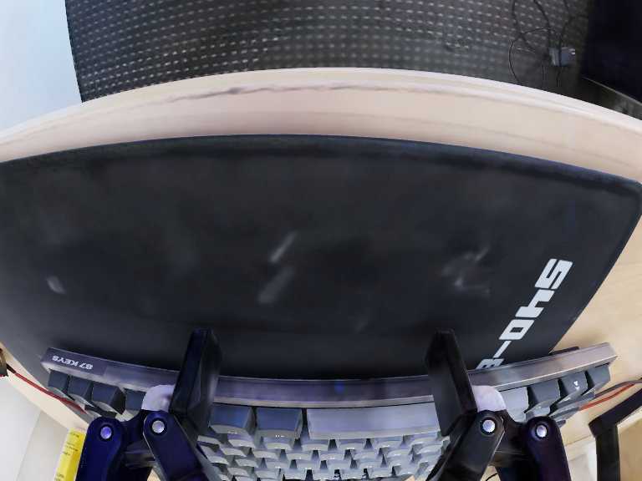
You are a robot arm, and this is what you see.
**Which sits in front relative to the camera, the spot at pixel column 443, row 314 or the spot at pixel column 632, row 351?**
The spot at pixel column 443, row 314

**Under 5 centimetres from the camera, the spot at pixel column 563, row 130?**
Nope

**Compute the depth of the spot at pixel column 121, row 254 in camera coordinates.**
10.1 centimetres

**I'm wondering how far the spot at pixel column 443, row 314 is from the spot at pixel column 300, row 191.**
7.6 centimetres

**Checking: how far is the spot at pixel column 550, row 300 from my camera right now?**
11.7 centimetres

